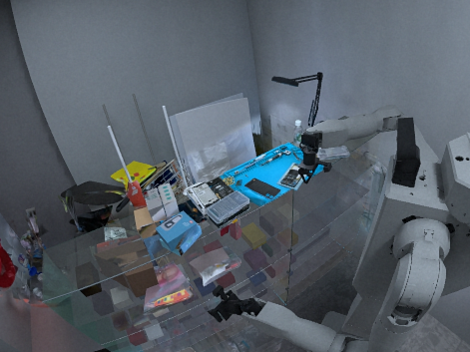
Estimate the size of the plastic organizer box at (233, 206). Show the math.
True span ≈ 17.7 cm
Opposite edges: (211, 220), (248, 198)
Span in the image = √((248 - 211)² + (220 - 198)²) = 43 px
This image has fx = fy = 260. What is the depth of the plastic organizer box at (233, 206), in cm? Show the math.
Distance from the camera = focal length × true span / span in the image = 260 × 17.7 / 43 = 107.0 cm
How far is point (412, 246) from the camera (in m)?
0.430
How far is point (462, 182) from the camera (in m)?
0.359
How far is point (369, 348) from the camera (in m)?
0.470
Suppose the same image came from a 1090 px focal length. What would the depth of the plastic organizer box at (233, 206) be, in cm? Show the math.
Distance from the camera = focal length × true span / span in the image = 1090 × 17.7 / 43 = 448.7 cm
